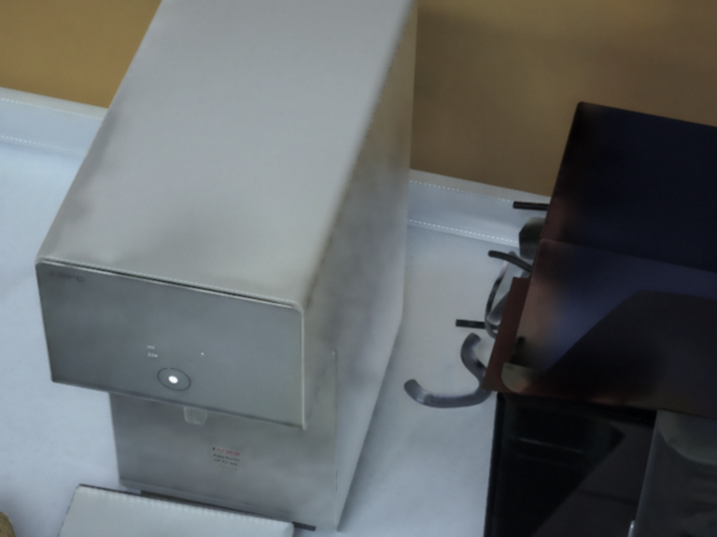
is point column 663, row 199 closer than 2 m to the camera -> Yes
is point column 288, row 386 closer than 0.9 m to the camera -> No
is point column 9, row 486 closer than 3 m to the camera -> Yes
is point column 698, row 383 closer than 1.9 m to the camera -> Yes
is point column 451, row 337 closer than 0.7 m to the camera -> No
